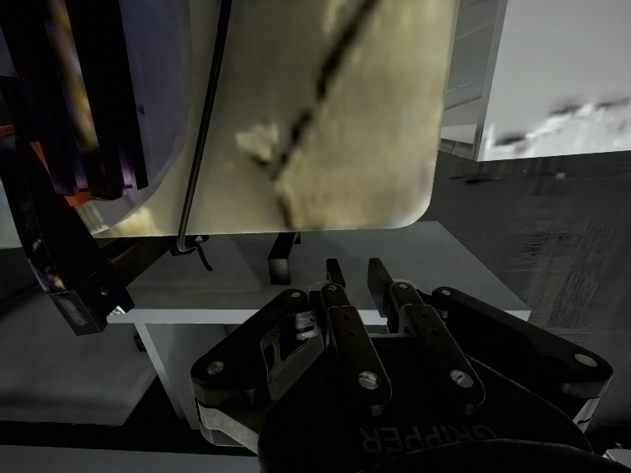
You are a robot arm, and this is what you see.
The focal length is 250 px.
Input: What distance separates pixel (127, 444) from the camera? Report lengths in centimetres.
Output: Approximately 23.2 centimetres.
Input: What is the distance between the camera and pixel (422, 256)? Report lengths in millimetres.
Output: Approximately 233 millimetres.
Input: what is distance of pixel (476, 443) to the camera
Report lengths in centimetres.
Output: Approximately 3.6 centimetres.
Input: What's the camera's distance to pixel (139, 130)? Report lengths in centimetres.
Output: Approximately 11.8 centimetres.
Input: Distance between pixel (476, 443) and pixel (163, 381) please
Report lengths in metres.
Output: Approximately 0.310 metres.
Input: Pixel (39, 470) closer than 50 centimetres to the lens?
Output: Yes.
